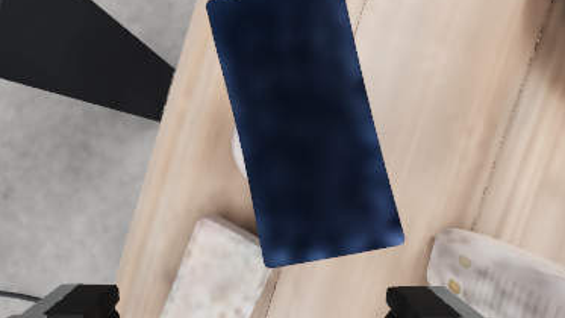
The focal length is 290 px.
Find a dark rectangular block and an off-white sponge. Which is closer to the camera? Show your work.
Dark rectangular block: at (294, 115), depth ≈ 12.8 cm
Off-white sponge: at (212, 306), depth ≈ 25.3 cm
Depths: 12.8 < 25.3
Answer: dark rectangular block
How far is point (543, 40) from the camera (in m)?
0.249
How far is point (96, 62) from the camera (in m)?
0.454
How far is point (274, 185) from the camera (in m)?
0.129
